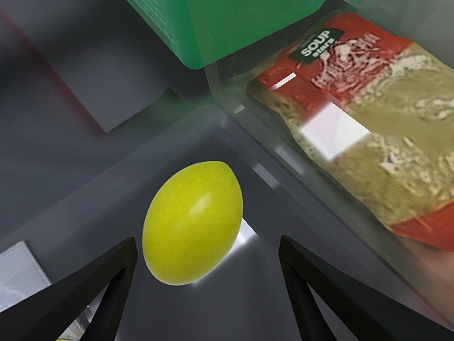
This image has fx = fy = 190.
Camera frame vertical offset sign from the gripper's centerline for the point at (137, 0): Up.
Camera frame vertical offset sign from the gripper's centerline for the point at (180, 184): Up.
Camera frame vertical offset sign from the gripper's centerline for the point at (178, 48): Up.
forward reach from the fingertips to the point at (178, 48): 12.3 cm.
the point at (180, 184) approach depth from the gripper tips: 0.9 cm.
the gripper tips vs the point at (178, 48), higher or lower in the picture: Lower.
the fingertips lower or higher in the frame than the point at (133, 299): Higher.
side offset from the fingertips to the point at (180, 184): Left: 1.4 cm.
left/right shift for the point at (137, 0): Left: 6.8 cm.
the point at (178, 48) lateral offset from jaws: Left: 2.7 cm.
